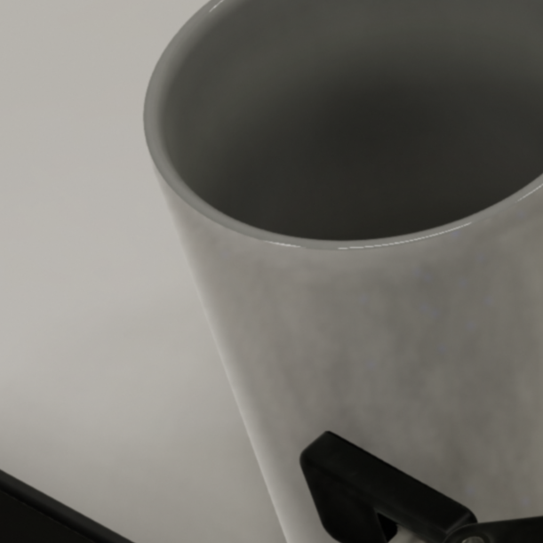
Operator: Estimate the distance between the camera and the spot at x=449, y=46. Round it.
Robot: Measured from the camera, the spot at x=449, y=46 is 57cm away.
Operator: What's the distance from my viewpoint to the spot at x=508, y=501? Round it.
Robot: Measured from the camera, the spot at x=508, y=501 is 55cm away.
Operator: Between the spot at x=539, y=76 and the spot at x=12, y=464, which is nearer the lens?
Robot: The spot at x=12, y=464 and the spot at x=539, y=76 differ in depth, and the closer of them is the spot at x=539, y=76.
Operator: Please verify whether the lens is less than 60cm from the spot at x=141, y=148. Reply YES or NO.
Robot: NO
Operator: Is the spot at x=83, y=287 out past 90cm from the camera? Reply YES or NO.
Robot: NO
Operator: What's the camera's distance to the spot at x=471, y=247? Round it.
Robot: In camera coordinates, the spot at x=471, y=247 has a depth of 50cm.
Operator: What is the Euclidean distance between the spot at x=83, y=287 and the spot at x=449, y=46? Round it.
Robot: Measured point to point, the spot at x=83, y=287 and the spot at x=449, y=46 are 15cm apart.
